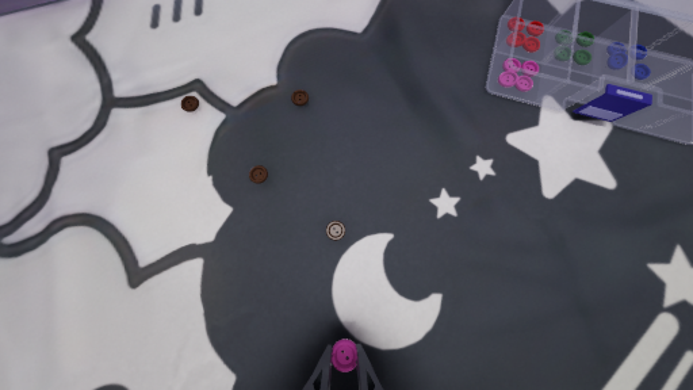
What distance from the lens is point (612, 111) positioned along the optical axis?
125 millimetres

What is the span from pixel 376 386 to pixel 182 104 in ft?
0.584

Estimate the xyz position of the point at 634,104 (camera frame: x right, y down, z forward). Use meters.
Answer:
(0.159, -0.050, 0.117)

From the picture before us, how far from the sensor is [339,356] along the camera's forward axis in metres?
0.085

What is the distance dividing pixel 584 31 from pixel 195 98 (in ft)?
0.855

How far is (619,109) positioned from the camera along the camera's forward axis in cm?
12.2

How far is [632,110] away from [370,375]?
195 millimetres

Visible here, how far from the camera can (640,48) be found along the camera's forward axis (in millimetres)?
141

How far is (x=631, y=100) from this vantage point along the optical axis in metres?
0.115

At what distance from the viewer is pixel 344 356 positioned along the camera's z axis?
8.5 cm

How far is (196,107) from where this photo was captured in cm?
13.7

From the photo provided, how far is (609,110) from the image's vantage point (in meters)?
0.125

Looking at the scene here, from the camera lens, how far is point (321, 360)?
74mm

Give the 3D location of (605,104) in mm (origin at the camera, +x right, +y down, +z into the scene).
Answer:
(149, -52, 122)

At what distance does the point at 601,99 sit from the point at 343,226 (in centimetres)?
16.3

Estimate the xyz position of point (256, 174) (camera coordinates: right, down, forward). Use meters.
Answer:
(-0.054, -0.013, 0.129)
